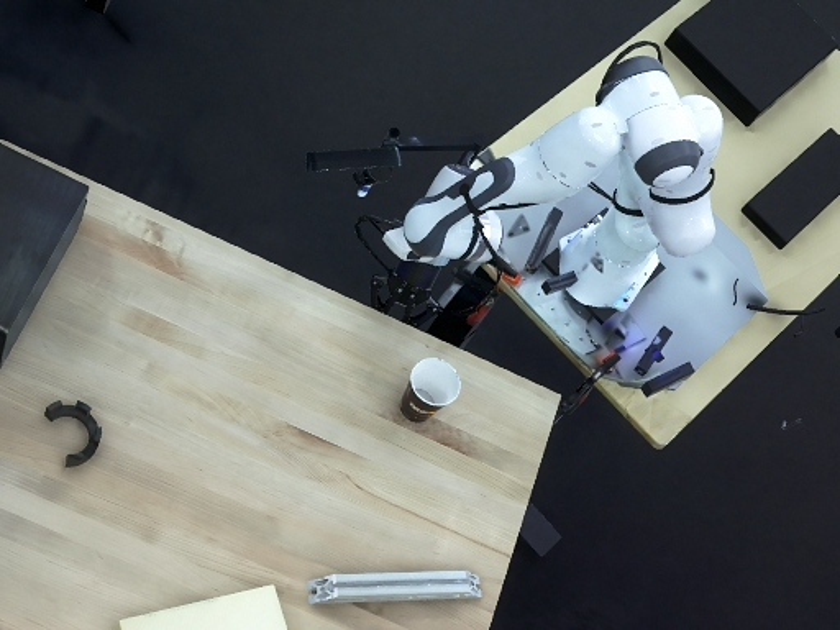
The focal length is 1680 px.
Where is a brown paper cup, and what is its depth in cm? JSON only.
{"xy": [425, 399], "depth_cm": 295.0}
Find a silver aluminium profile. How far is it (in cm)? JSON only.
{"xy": [445, 589], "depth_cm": 276.8}
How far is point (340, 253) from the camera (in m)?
4.084
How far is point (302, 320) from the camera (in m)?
2.955
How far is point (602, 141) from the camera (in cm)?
263.3
